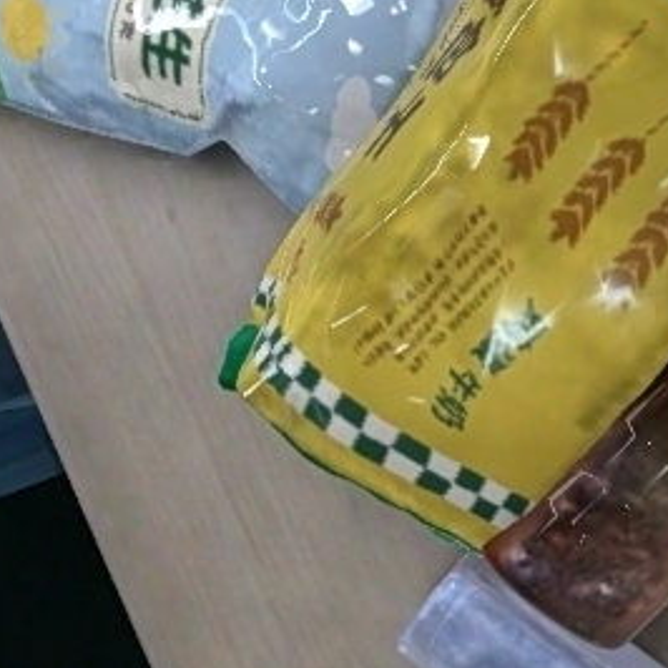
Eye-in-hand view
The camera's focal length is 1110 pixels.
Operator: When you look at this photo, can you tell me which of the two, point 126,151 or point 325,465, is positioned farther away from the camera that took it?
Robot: Point 126,151
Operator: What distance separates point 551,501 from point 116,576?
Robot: 175 millimeters
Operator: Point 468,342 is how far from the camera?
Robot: 277 millimeters
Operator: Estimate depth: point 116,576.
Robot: 400 millimeters
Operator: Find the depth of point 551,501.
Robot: 296 millimeters
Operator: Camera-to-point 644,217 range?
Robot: 267 millimeters
